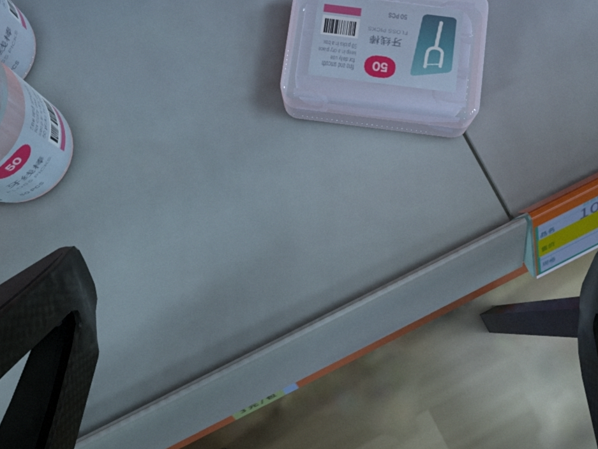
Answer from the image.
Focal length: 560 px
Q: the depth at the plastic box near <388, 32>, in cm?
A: The depth is 23 centimetres.
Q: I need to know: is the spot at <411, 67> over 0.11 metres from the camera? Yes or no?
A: Yes
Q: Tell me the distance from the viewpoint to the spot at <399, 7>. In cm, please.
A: Depth: 23 centimetres.
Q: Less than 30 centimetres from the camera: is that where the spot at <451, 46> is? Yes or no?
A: Yes
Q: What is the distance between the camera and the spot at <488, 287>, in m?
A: Roughly 1.03 metres.
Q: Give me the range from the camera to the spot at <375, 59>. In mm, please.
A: Depth: 226 millimetres.
